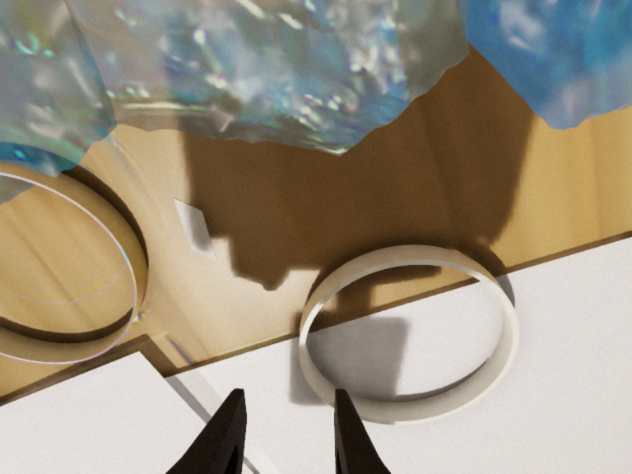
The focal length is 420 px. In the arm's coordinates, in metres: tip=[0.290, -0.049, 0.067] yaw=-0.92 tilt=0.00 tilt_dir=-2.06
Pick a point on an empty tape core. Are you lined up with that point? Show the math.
Empty tape core: pixel (86, 196)
Where the gripper would land: (295, 317)
Error right in the picture ≈ -0.065 m
Error up in the picture ≈ 0.053 m
Picture right, in the arm's axes = (cos(yaw), sin(yaw)) = (cos(-0.92), sin(-0.92)) = (0.606, -0.796)
Picture up, in the arm's axes = (-sin(yaw), cos(yaw)) = (0.796, 0.606)
Move = error right × picture right + error up × picture up = -0.065 × (0.606, -0.796) + 0.053 × (0.796, 0.606) = (0.003, 0.084) m
New position = tip + move = (0.290, -0.049) + (0.003, 0.084) = (0.293, 0.035) m
Length of the move = √(0.003² + 0.084²) = 0.084 m
Lined up (within 0.02 m)? 0.084 ≥ 0.02, so no
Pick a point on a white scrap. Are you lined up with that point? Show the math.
White scrap: pixel (196, 237)
Where the gripper would land: (295, 317)
Error right in the picture ≈ -0.034 m
Error up in the picture ≈ 0.036 m
Picture right, in the arm's axes = (cos(yaw), sin(yaw)) = (cos(-0.92), sin(-0.92)) = (0.606, -0.796)
Picture up, in the arm's axes = (-sin(yaw), cos(yaw)) = (0.796, 0.606)
Move = error right × picture right + error up × picture up = -0.034 × (0.606, -0.796) + 0.036 × (0.796, 0.606) = (0.008, 0.049) m
New position = tip + move = (0.290, -0.049) + (0.008, 0.049) = (0.298, 0.000) m
Length of the move = √(0.008² + 0.049²) = 0.050 m
Lined up (within 0.02 m)? 0.050 ≥ 0.02, so no
